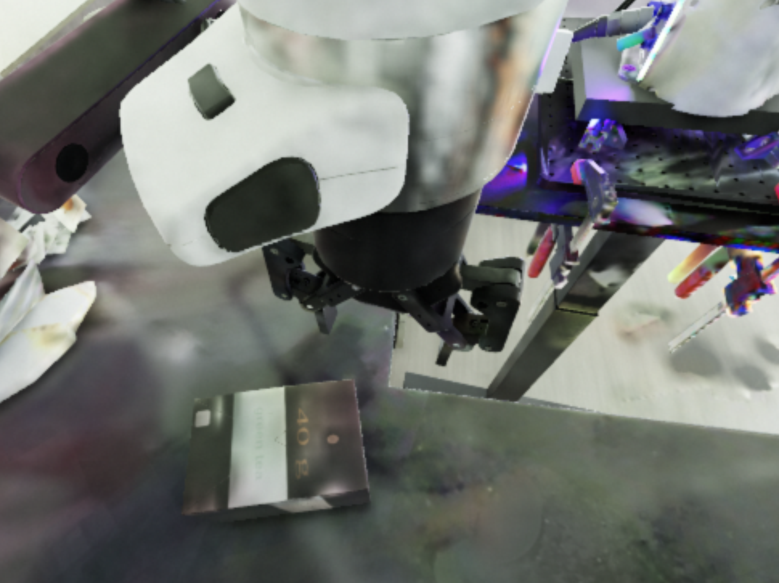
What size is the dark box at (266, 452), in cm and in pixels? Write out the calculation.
Physical size ≈ 12.8 cm
Opposite edges: (188, 463), (362, 439)
Size in the image = √((362 - 188)² + (463 - 439)²) = 176 px
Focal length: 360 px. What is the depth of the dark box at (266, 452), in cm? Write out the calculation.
Distance = focal length × physical size / size in the image = 360 × 12.8 / 176 = 26.2 cm
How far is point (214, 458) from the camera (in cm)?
26.6
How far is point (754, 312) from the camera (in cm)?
135.5
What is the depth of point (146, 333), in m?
0.427
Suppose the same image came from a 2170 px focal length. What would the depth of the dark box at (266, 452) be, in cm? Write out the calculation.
Distance = focal length × physical size / size in the image = 2170 × 12.8 / 176 = 157.8 cm
